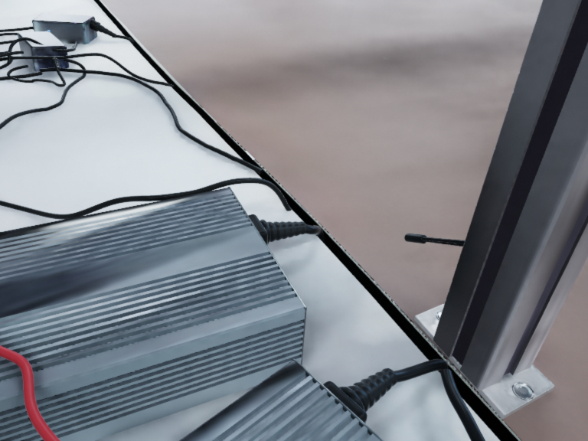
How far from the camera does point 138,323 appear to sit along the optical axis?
9.35 inches

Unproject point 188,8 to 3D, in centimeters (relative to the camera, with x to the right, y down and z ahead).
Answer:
(-20.0, -40.2, 93.4)

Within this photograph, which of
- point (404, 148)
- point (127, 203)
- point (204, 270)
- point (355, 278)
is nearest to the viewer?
point (204, 270)

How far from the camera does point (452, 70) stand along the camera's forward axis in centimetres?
70.1

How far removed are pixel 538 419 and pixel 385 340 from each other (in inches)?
3.46

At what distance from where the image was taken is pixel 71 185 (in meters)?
0.43

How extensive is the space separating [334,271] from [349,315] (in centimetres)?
4.2

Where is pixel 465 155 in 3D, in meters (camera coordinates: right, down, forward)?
(0.169, -0.064, 0.493)

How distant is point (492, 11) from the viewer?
1.00m

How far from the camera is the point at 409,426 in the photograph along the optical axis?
0.26 meters

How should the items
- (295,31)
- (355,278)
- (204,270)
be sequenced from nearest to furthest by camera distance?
1. (204,270)
2. (355,278)
3. (295,31)

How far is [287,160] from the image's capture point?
46.8 cm

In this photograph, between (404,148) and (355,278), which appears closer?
(355,278)

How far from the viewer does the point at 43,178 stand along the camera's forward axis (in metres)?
0.43

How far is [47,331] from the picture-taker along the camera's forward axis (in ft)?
0.76

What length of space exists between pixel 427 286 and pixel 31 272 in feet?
0.80

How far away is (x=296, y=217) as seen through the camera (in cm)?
40.1

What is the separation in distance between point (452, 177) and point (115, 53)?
20.69 inches

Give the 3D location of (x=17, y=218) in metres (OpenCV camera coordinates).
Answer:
(-0.218, -0.002, 0.384)

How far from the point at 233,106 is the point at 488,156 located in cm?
27.9

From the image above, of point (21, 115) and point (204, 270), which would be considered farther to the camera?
point (21, 115)

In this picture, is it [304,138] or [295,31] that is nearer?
[304,138]

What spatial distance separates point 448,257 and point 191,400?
0.21 meters
